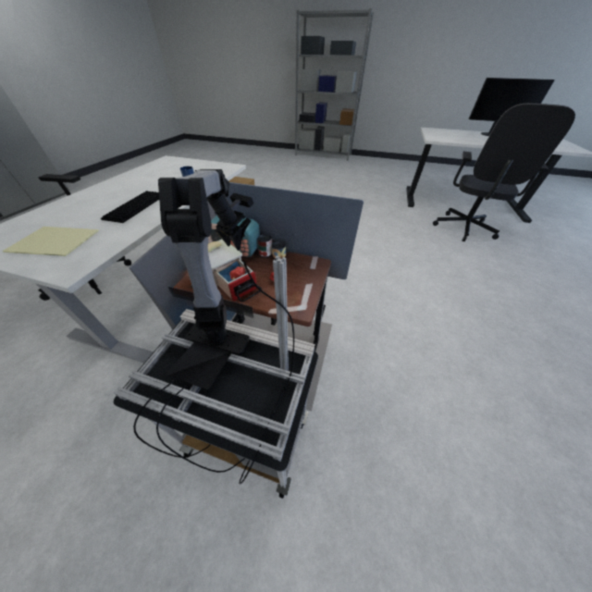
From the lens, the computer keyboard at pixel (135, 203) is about 51.1 in away.
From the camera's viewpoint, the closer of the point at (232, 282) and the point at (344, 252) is the point at (232, 282).
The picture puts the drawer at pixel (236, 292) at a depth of 34.4 in.
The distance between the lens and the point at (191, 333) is 30.1 in.
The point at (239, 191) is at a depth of 39.6 in.
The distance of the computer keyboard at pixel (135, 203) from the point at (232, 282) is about 36.3 in.
